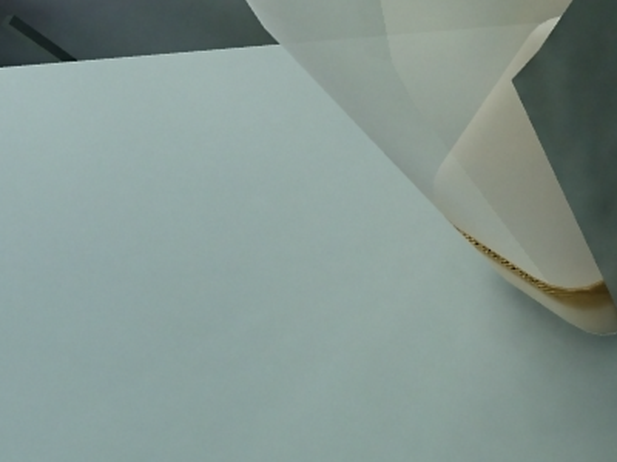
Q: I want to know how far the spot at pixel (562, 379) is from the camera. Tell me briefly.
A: About 201 mm.
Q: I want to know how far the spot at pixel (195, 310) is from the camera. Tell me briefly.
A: About 314 mm.
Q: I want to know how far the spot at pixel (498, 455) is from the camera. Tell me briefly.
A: About 204 mm.
